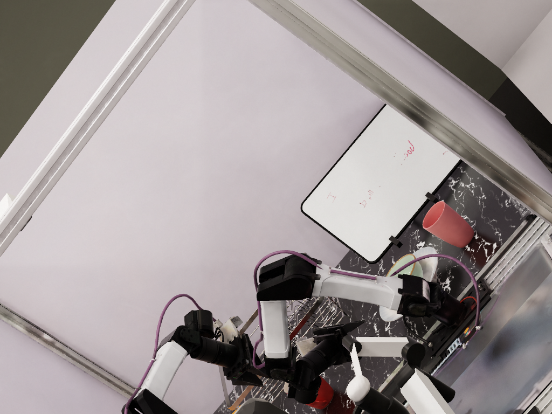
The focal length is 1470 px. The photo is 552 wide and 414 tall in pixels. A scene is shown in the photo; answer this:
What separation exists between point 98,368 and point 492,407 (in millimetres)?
1469

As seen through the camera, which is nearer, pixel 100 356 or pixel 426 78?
pixel 426 78

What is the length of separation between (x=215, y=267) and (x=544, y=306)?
1276 mm

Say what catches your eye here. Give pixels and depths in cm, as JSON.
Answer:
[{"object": "silver wire dish rack", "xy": [306, 318], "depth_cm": 373.5}, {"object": "whiteboard", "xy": [407, 167], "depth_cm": 381.3}, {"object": "pink cup", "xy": [447, 226], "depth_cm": 342.6}]

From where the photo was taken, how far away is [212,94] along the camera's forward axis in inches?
152.68

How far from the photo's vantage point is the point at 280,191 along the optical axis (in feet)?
13.110

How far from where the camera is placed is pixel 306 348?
3.481 meters

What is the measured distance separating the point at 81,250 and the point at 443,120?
4.998 ft

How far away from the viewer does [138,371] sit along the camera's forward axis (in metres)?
4.140

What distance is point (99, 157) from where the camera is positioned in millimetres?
3904

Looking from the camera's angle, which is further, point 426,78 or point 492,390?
point 426,78

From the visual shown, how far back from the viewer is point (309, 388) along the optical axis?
3389 millimetres

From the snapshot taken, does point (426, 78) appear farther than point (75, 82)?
No

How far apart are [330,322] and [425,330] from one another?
0.525 metres

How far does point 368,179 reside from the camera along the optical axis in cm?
384.9

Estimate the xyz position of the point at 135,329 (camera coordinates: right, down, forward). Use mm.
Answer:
(-391, 340, 4092)

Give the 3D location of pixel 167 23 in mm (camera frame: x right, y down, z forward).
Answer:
(-200, -338, 2704)

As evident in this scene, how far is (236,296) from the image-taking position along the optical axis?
13.426ft
